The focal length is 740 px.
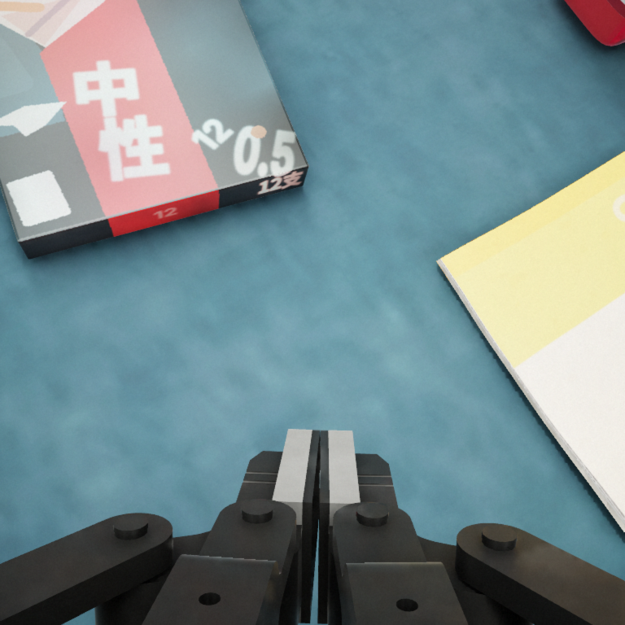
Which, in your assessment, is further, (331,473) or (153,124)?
(153,124)

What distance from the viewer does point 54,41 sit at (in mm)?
264

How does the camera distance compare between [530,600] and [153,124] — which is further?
[153,124]

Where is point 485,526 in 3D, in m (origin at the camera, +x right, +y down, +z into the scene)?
(0.026, 0.032, 0.112)

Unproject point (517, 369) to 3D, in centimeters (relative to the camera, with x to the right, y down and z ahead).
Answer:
(7.3, 2.0, 26.4)

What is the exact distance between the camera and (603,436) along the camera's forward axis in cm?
26.1

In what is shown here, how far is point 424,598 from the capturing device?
85 millimetres

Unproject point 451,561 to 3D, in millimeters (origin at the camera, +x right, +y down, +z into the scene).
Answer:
(21, 37, 112)

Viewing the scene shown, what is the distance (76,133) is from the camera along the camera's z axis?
25.5cm

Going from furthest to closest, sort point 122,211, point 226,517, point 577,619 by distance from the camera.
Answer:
point 122,211
point 226,517
point 577,619

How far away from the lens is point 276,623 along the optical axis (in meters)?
0.10

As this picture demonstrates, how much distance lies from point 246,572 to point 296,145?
0.20 metres

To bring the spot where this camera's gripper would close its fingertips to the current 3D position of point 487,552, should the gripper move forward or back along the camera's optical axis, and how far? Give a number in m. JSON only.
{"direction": "back", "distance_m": 0.048}

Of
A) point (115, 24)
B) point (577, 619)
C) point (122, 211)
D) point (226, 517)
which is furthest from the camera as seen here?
point (115, 24)

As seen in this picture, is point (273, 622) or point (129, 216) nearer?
point (273, 622)

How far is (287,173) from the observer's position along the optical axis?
264 mm

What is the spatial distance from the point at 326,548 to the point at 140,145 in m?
0.18

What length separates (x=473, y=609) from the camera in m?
0.10

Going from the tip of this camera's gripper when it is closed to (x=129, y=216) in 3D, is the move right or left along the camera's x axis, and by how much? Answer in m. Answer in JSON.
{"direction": "left", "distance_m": 0.063}

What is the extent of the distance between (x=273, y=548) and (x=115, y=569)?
0.071ft

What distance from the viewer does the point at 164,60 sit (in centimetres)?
26.8

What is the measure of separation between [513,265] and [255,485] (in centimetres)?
17.2

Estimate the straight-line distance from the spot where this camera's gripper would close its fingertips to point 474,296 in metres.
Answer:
0.14

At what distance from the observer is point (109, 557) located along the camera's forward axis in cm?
10.2

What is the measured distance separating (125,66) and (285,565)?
8.40 inches

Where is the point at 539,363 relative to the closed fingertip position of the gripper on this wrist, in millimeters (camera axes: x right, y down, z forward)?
(80, -18, 113)
